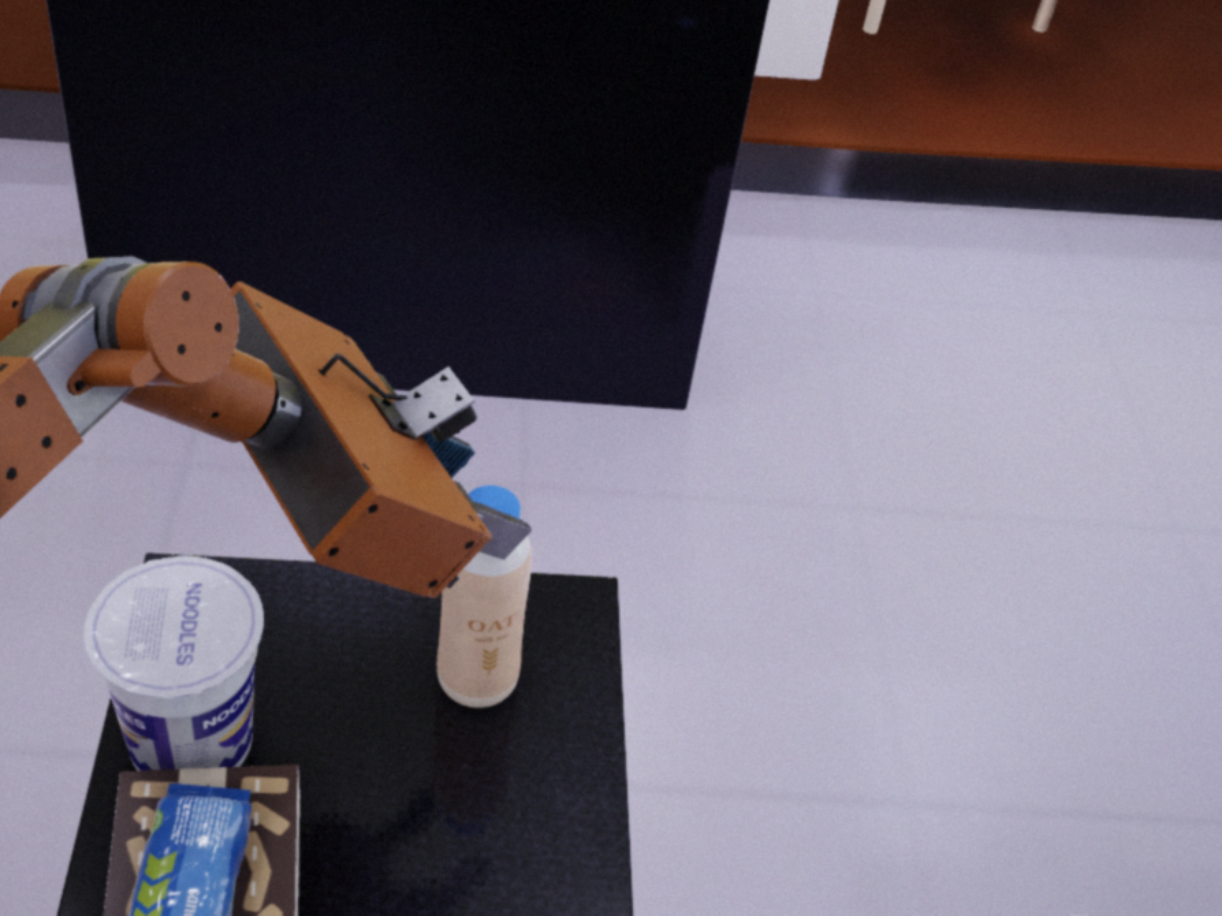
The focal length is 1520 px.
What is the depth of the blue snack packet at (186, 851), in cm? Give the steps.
Real size ≈ 5.0 cm
Endpoints: (146, 843), (240, 863)
Apparent size = √((240 − 146)² + (863 − 843)²) = 96 px
Distance = focal length × real size / apparent size = 1520 × 5.0 / 96 = 79.2 cm
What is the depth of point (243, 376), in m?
0.667
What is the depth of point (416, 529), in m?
0.689
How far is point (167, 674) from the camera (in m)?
0.814
